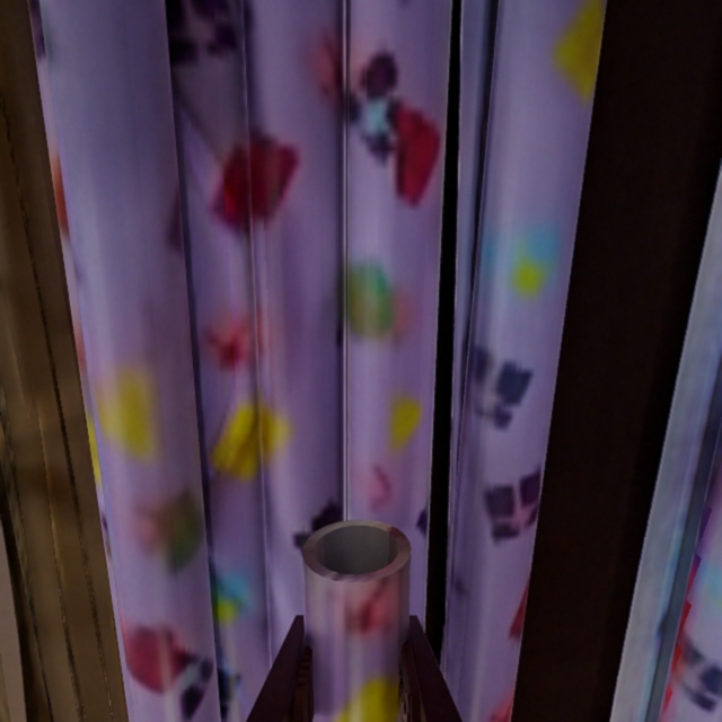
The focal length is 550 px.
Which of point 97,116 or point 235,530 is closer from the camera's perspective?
point 97,116

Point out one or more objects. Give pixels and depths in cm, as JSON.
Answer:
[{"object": "purple roll", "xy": [281, 65], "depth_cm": 14.7}]

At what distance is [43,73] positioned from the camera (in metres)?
0.150

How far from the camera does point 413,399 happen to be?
0.564 feet

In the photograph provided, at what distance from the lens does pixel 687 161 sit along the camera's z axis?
18.0 cm

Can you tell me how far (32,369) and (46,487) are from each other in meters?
0.045

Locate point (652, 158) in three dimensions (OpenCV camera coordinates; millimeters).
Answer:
(95, -66, 180)

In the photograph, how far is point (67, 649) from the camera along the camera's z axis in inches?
8.72

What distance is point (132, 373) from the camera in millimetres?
145

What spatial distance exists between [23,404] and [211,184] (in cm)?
10.8

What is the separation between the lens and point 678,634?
215 millimetres

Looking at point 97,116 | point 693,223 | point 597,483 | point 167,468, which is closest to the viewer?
point 97,116

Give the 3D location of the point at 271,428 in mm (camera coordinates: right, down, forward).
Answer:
(-29, 22, 177)

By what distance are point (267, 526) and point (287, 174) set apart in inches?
4.57

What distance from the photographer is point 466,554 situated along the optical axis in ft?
0.621

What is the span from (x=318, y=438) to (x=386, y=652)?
2.53 inches

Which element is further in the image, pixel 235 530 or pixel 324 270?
pixel 235 530

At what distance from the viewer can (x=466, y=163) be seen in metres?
0.167
